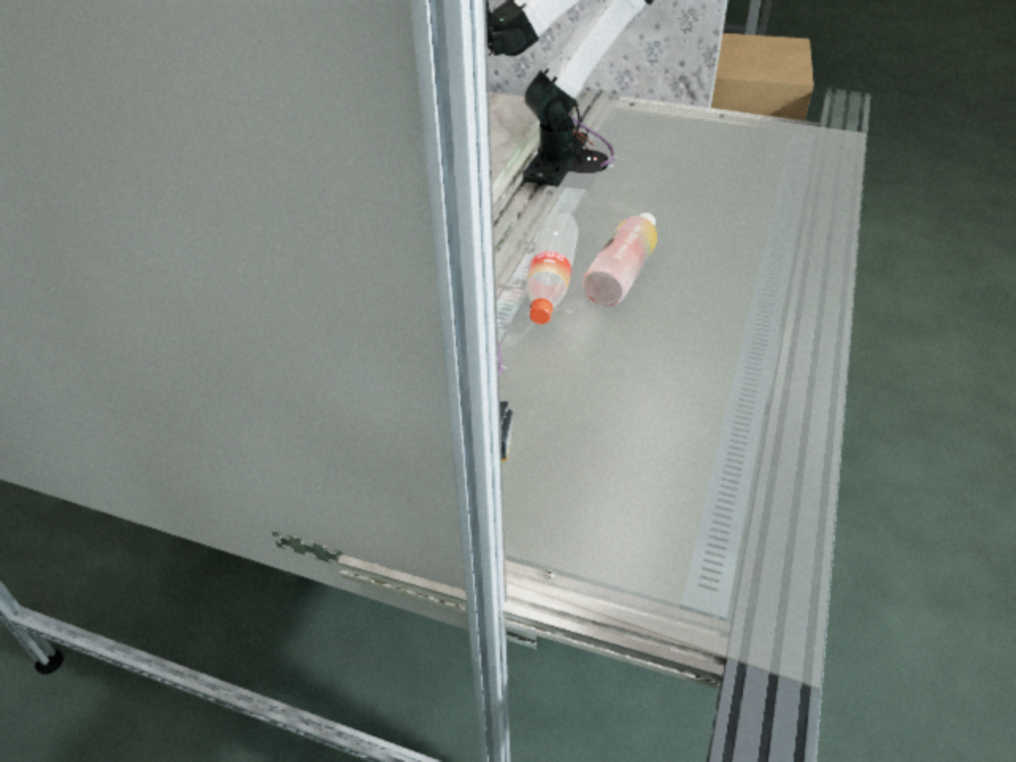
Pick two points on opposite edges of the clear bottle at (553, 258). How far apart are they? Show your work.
Actual size ≈ 6.0 cm
Edges: (533, 253), (572, 263)
Size in pixels = √((572 - 533)² + (263 - 253)²) = 40 px
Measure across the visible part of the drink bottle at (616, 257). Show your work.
Actual size ≈ 6.4 cm
Edges: (603, 248), (639, 272)
Size in pixels = √((639 - 603)² + (272 - 248)²) = 43 px
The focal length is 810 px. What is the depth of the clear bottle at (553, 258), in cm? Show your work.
Distance from the camera = focal length · actual size / size in pixels = 810 · 6.0 / 40 = 121.5 cm
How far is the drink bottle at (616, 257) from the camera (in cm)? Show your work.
Distance from the camera = focal length · actual size / size in pixels = 810 · 6.4 / 43 = 120.6 cm
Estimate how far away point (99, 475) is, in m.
0.98
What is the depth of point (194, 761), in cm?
149.8
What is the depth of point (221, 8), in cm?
49.8
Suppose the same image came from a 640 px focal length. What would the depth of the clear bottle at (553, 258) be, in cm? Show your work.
Distance from the camera = focal length · actual size / size in pixels = 640 · 6.0 / 40 = 96.0 cm
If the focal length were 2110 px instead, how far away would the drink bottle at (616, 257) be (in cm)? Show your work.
Distance from the camera = focal length · actual size / size in pixels = 2110 · 6.4 / 43 = 314.0 cm
